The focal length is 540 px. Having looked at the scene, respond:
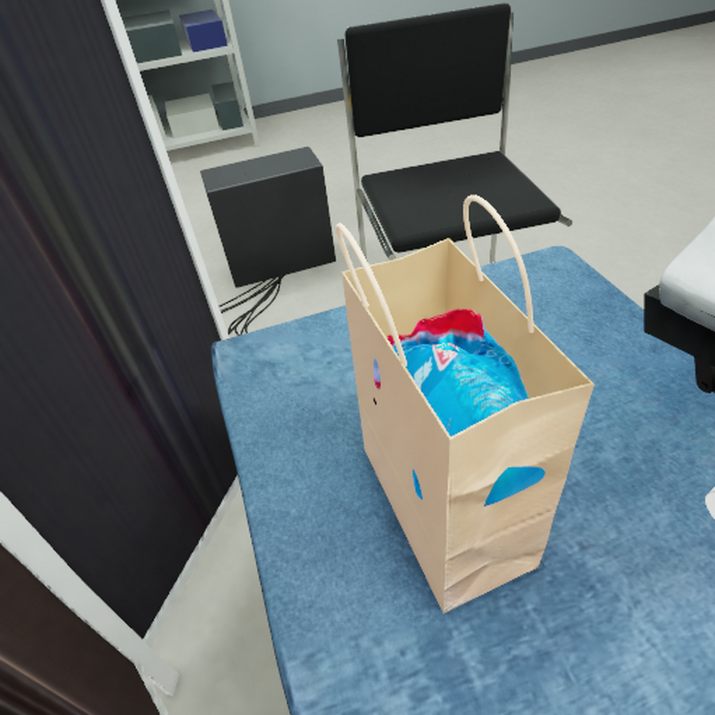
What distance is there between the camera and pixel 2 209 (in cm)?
62.0

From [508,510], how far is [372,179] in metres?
1.427

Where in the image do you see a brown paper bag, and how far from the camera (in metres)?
[508, 537], 0.465 metres

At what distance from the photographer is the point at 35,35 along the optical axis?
0.622 m

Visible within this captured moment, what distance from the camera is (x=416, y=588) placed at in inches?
20.62

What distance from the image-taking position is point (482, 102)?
166.0 cm

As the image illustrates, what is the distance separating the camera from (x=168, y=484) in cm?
101.3

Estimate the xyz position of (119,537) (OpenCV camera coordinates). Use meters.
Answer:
(-0.402, 0.305, 0.905)

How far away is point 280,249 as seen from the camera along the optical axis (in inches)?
83.24

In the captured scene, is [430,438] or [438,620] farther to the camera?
[438,620]

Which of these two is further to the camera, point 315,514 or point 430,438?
point 315,514

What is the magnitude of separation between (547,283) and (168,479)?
2.496ft

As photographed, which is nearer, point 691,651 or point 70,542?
point 691,651

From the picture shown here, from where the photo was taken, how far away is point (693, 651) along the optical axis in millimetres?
463

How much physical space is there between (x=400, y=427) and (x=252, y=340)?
0.433m

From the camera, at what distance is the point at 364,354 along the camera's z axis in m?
0.482

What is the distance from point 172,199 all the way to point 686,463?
2.702 feet

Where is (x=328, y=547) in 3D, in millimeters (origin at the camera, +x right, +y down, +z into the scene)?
(-31, 200, 563)
